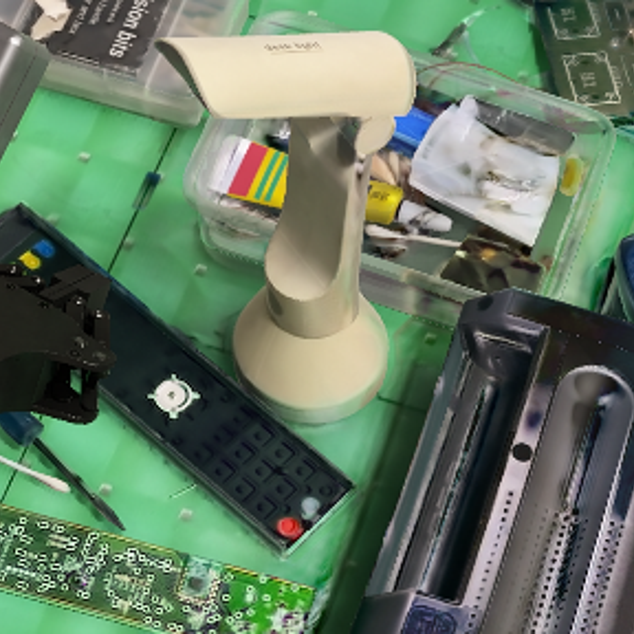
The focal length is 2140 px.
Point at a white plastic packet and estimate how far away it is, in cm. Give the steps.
Location: (461, 179)
Edges: (427, 132), (550, 202)
Apparent size = √((550 − 427)² + (202 − 132)²) = 142 px
Physical size ≈ 6.4 cm
Distance = focal length × physical size ÷ apparent size = 2140 × 6.4 ÷ 142 = 96.5 cm
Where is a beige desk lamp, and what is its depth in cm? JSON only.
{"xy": [311, 302], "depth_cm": 86.5}
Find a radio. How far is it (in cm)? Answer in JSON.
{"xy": [569, 494], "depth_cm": 84.2}
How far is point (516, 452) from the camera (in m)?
0.844
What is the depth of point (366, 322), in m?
0.905
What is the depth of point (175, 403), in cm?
91.4
